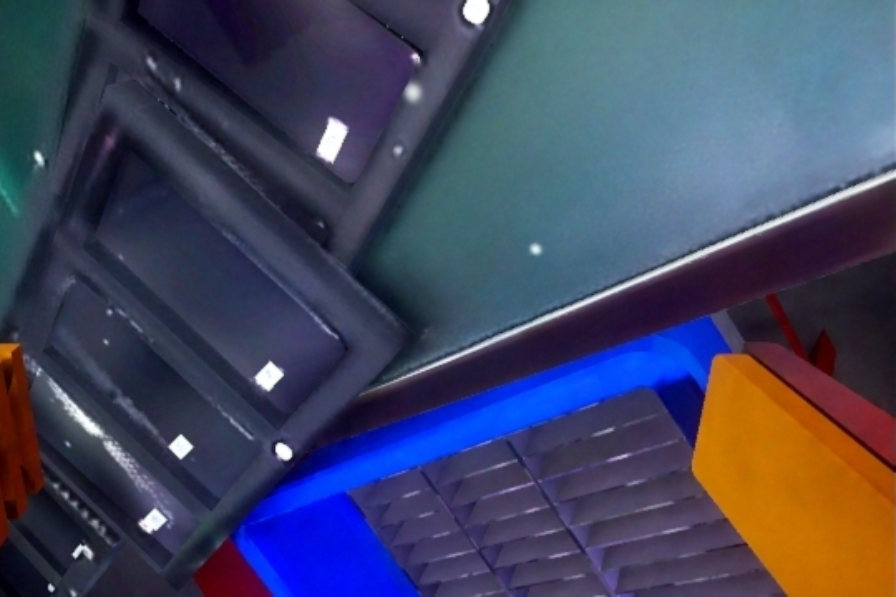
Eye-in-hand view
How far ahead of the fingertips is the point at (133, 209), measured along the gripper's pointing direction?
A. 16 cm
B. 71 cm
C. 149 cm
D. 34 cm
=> D. 34 cm
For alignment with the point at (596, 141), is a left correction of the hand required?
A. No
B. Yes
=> A. No
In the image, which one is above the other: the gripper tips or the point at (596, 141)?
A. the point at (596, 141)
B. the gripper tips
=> A. the point at (596, 141)
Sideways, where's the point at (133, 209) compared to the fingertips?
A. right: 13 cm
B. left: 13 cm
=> B. left: 13 cm
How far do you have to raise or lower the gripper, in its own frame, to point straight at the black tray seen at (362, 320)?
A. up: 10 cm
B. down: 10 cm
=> B. down: 10 cm
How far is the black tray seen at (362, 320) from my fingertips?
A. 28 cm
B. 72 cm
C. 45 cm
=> A. 28 cm
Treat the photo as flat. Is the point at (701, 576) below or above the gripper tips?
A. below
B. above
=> A. below
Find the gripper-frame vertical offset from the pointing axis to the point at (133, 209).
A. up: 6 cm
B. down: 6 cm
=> B. down: 6 cm
